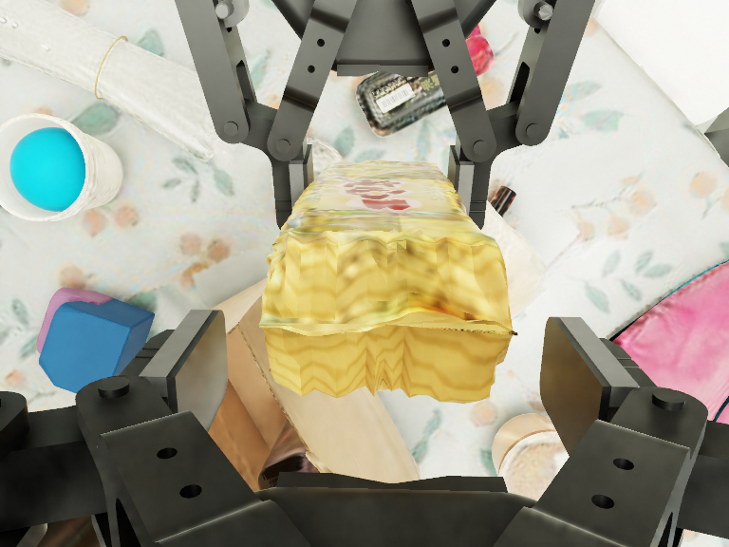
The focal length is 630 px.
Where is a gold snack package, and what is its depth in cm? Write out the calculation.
Position in the image: (389, 302)
Edge pixels: (266, 274), (507, 285)
Apparent size = √((507 − 266)² + (285 − 274)²) = 241 px
Actual size ≈ 5.6 cm
Depth = focal length × actual size ÷ apparent size = 630 × 5.6 ÷ 241 = 14.6 cm
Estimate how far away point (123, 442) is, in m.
0.08
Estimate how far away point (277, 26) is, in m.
0.50
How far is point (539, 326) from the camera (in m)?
0.53
